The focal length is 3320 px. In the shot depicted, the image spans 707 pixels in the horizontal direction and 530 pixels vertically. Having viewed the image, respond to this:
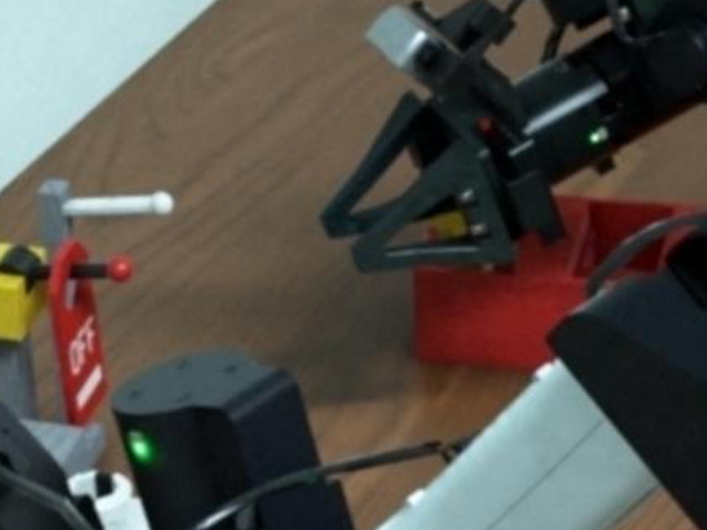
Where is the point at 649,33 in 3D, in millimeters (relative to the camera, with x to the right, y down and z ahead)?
(148, -115, 1657)

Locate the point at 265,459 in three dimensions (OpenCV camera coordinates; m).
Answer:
(-0.032, 0.072, 1.224)

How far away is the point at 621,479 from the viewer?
107.9 centimetres

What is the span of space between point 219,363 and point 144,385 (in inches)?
1.15

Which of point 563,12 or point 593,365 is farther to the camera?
point 563,12

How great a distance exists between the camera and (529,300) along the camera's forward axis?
1817 millimetres

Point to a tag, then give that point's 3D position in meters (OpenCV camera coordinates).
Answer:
(75, 383), at (-0.138, 0.059, 1.648)

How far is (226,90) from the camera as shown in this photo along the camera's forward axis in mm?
2150

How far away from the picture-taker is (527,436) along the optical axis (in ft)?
3.623

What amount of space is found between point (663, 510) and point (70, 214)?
34.2 centimetres

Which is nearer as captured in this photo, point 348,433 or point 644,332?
point 644,332

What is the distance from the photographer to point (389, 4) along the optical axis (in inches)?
88.73

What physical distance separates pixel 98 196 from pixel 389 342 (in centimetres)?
25.3

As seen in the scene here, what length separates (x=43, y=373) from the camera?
1854mm

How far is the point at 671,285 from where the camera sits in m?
1.084

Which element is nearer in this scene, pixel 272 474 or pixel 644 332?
pixel 644 332

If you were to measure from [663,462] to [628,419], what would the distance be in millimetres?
17

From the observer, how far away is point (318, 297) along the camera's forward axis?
1.917 meters
